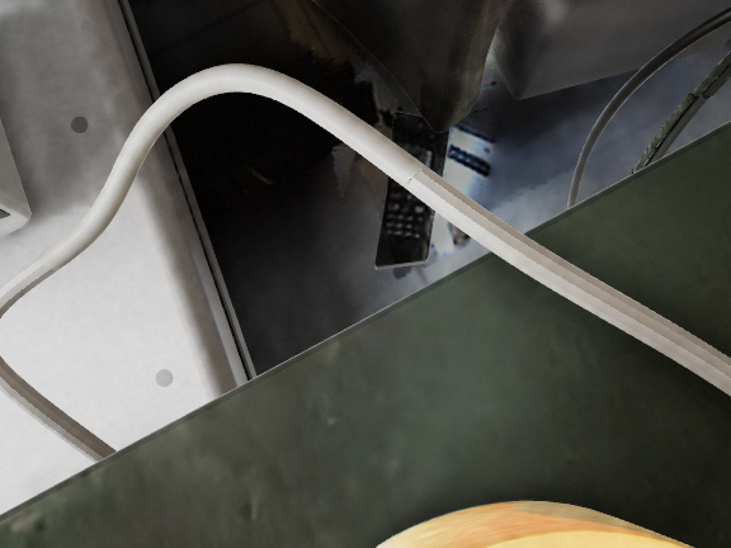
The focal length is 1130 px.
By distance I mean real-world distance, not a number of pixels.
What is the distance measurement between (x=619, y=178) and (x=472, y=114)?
151 millimetres

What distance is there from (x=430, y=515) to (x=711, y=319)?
0.226ft

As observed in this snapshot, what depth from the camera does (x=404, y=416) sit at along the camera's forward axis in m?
0.226

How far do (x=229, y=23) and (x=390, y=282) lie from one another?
0.956 ft

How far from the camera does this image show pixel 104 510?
0.224m

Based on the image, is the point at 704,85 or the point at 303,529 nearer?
the point at 303,529

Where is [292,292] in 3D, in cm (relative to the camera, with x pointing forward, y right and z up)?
(105.2, -6.8, -1.7)

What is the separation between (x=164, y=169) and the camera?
2.632 feet

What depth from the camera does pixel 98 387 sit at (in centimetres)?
76.3

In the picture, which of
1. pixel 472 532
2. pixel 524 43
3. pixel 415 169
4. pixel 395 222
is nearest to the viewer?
pixel 472 532

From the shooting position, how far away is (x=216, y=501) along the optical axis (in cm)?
22.4

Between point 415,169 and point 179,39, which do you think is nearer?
point 415,169

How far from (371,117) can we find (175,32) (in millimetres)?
204

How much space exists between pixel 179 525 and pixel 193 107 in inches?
34.67

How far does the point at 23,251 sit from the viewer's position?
2.535 feet

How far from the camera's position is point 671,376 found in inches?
8.95

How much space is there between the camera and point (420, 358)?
0.746 feet

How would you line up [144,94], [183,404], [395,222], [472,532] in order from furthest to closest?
[395,222], [144,94], [183,404], [472,532]

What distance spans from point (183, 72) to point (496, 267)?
0.888 meters

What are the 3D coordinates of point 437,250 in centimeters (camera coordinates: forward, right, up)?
(105.6, 6.7, 2.2)

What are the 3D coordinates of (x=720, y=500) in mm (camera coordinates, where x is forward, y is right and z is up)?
(225, 70, -45)

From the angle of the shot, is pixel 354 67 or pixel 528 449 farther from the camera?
pixel 354 67

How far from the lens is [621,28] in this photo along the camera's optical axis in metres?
0.902
